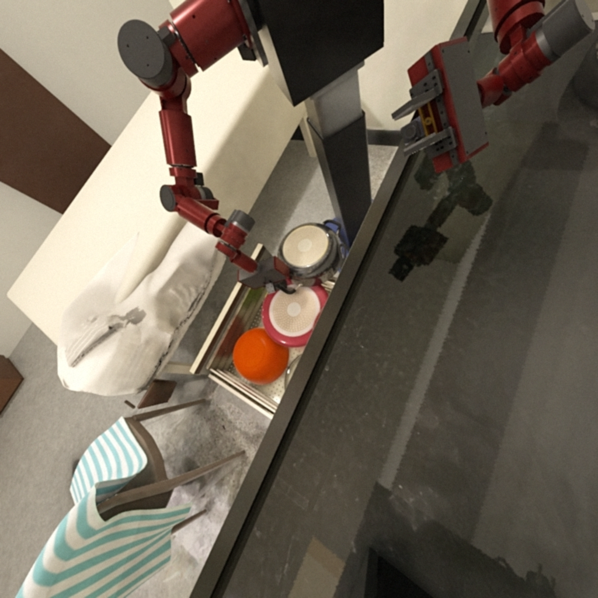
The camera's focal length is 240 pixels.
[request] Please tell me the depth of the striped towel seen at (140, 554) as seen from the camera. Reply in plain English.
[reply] Somewhere near 818 mm.
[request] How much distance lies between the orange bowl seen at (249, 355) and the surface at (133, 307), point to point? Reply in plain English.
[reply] approx 575 mm
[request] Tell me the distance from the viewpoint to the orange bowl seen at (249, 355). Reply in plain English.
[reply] The camera is 858 mm from the orange bowl seen at (249, 355).
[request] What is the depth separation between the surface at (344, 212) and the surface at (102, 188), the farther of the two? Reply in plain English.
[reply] By about 215 mm.
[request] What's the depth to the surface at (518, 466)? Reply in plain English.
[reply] Estimated at 355 mm.
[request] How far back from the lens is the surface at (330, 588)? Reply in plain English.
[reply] Its depth is about 379 mm.
